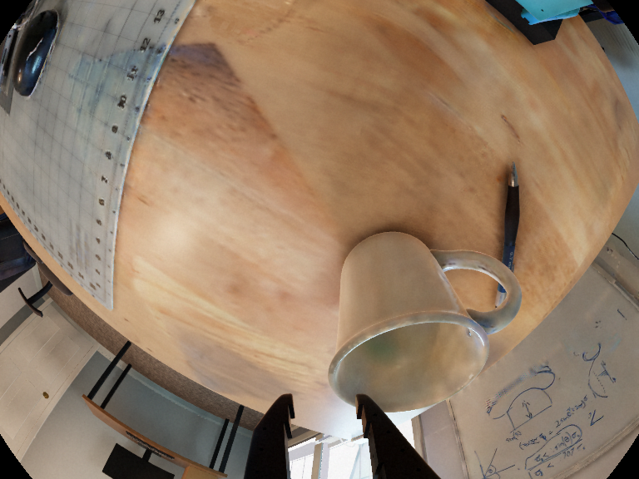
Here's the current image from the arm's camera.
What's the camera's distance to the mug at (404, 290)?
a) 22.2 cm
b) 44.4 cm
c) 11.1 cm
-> c
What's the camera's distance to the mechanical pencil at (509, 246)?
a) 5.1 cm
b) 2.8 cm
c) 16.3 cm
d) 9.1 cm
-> c
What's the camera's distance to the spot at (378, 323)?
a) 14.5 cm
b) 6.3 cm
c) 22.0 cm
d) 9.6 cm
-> d
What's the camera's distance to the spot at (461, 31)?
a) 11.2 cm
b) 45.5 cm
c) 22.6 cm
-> a
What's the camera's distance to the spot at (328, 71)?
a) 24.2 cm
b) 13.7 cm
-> b
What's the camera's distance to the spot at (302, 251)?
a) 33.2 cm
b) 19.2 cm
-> b
